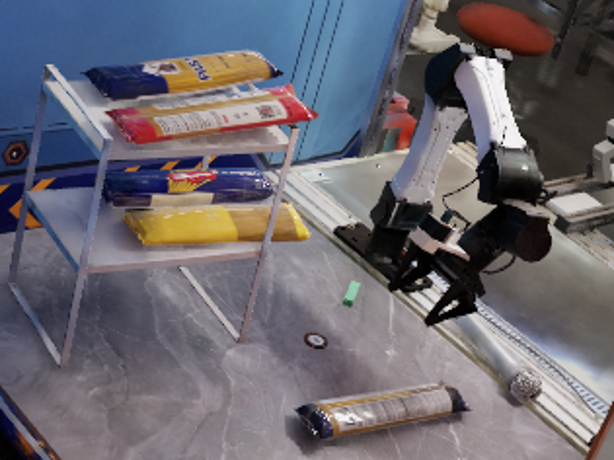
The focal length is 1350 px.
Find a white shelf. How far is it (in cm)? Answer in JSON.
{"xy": [69, 223], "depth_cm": 185.4}
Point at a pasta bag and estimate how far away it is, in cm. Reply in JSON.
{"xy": [205, 117], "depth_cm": 176.6}
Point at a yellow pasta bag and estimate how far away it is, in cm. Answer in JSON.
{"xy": [213, 227], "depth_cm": 189.9}
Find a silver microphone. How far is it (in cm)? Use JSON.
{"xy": [498, 357], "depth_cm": 210.8}
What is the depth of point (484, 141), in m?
1.969
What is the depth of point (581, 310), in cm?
236.7
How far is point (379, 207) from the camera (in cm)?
227.3
